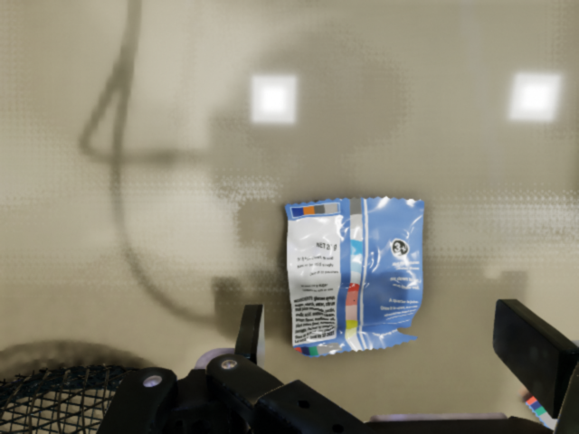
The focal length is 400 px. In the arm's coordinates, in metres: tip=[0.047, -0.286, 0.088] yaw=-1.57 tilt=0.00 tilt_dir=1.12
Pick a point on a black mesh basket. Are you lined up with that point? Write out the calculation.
Black mesh basket: at (49, 374)
Going straight down, the gripper lands at: (358, 280)
Gap right in the picture ~ -0.153 m
Gap up in the picture ~ -0.041 m
Picture right, in the arm's axes = (cos(yaw), sin(yaw)) = (cos(-1.57), sin(-1.57)) = (0.001, -1.000)
Picture up, in the arm's axes = (-sin(yaw), cos(yaw)) = (1.000, 0.001)
Move = gap right * picture right + gap up * picture up = -0.153 * (0.001, -1.000) + (-0.041) * (1.000, 0.001) = (-0.041, 0.153) m
Target = tip + move = (0.047, -0.286) + (-0.041, 0.153) = (0.006, -0.133) m
Distance to move = sqrt((-0.041)**2 + 0.153**2) = 0.158 m
Lined up (within 0.02 m)? 0.158 >= 0.02, so no
